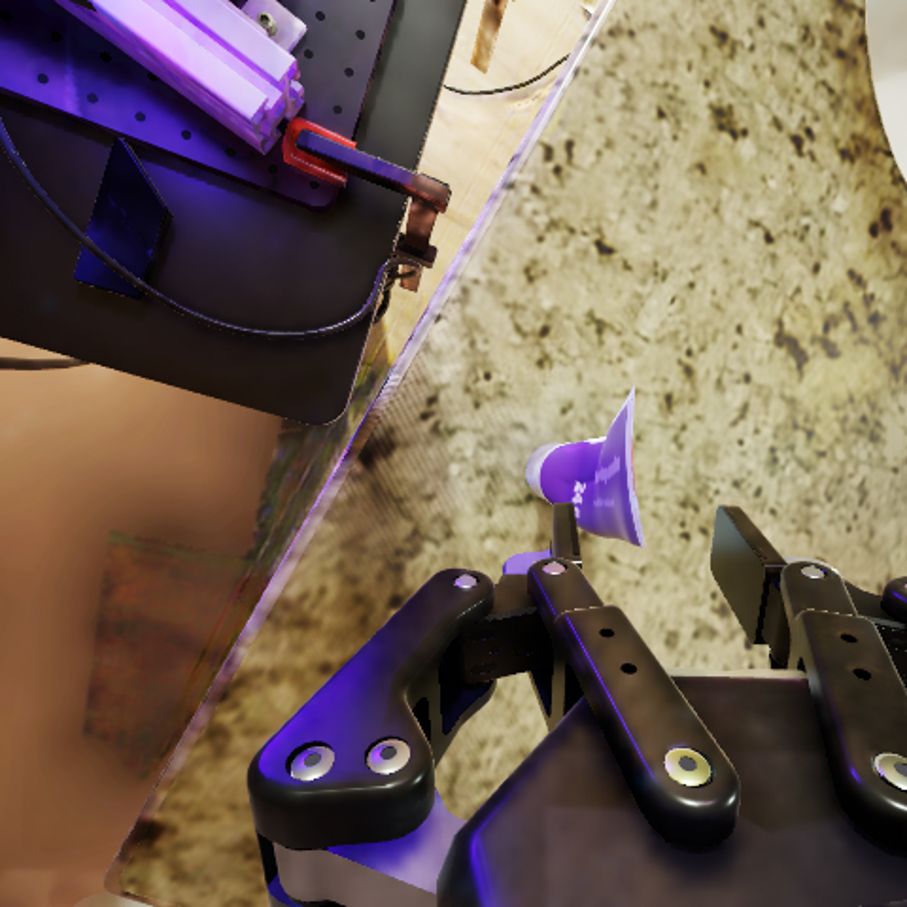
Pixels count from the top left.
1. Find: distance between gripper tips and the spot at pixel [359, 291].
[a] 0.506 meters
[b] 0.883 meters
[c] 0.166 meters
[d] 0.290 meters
d
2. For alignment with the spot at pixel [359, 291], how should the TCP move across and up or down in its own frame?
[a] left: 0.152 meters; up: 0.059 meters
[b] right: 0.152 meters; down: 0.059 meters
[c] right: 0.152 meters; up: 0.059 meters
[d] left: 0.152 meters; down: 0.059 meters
a
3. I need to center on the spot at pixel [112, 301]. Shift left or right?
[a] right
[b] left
b
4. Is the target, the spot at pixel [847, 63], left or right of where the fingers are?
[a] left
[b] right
b
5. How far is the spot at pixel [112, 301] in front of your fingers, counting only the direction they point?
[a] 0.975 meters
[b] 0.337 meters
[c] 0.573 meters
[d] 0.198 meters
d
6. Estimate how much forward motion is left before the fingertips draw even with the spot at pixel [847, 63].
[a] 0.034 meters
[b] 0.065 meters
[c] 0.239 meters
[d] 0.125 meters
c
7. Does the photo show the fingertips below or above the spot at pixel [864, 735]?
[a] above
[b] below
a
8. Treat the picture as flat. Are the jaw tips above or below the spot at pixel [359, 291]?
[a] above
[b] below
b
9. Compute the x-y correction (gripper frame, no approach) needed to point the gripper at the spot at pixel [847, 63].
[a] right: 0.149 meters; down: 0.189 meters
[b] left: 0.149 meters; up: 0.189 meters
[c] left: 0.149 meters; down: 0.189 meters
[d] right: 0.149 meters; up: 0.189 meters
d
